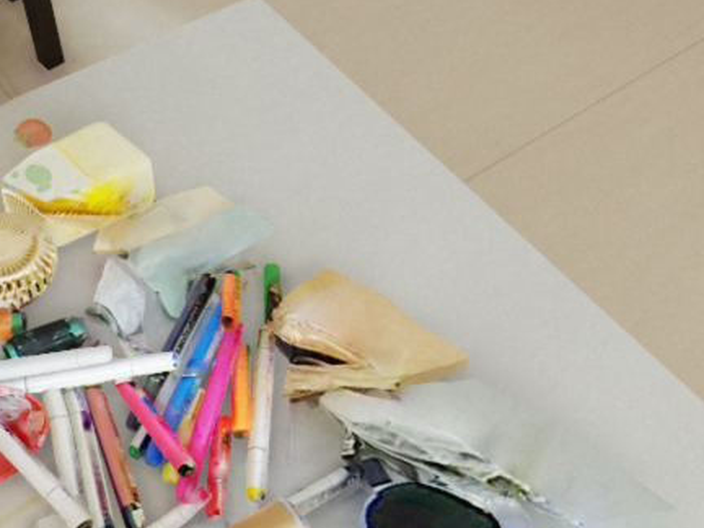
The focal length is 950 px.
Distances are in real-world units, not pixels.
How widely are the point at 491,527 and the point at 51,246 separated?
392 mm

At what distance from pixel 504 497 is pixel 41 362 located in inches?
13.18

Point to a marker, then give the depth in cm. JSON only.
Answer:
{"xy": [74, 400], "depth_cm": 67.8}

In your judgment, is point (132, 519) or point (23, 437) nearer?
point (132, 519)

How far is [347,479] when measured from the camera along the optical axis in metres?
0.660

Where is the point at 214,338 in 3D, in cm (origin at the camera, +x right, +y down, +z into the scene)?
(-10.3, 5.5, 70.8)

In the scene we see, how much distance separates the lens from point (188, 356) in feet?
2.318

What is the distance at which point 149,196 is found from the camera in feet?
2.576

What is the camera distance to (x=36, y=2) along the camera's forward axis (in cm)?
137.6

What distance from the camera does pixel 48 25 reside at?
1420 mm

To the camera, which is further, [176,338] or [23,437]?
[176,338]

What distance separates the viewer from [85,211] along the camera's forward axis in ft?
2.459

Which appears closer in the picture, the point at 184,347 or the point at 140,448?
the point at 140,448

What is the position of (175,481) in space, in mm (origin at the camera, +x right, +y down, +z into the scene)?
(-122, 149, 656)

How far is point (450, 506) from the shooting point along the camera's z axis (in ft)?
1.957

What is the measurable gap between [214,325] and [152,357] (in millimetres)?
57

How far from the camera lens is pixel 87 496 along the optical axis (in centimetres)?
63.9

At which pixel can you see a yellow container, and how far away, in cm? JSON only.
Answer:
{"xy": [96, 173], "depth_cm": 74.1}

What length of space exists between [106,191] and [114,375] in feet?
0.513
